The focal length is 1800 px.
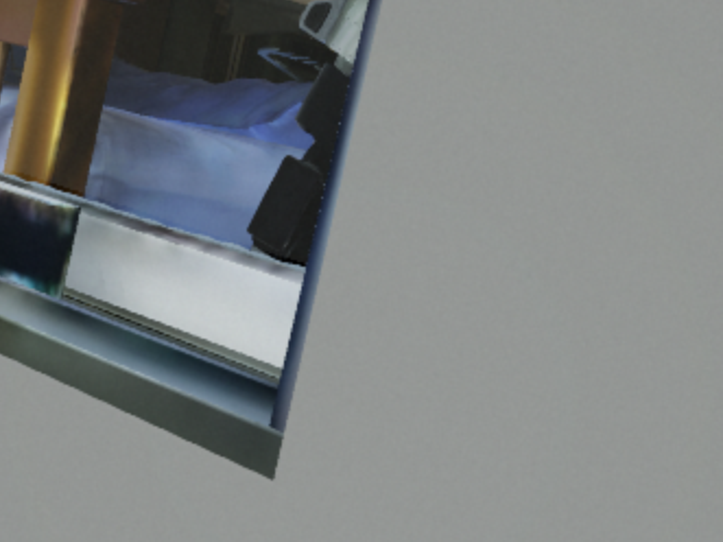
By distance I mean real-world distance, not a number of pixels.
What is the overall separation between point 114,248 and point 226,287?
0.400ft

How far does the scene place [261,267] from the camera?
1134mm

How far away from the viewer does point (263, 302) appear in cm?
112.5

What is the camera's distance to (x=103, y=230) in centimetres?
124.8

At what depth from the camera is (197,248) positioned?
117.8 cm

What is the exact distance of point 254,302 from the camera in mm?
1131

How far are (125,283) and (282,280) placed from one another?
0.16m

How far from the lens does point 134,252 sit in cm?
122.1

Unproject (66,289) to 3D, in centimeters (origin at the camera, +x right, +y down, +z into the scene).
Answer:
(-21.7, 1.4, 132.8)

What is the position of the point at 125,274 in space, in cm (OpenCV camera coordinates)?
(-16.0, 0.2, 122.5)

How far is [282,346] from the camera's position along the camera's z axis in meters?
1.11

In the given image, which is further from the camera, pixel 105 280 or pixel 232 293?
pixel 105 280

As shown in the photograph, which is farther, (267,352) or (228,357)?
(228,357)

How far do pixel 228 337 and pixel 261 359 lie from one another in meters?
0.04

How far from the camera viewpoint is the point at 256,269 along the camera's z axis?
44.61 inches

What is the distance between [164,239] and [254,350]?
4.77 inches

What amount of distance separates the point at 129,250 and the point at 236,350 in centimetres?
13.4

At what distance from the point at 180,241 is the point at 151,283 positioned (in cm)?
3.6

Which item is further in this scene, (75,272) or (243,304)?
(75,272)

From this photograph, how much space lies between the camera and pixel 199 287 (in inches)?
46.04

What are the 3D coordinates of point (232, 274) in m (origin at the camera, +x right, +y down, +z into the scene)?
(-0.082, 0.002, 1.148)
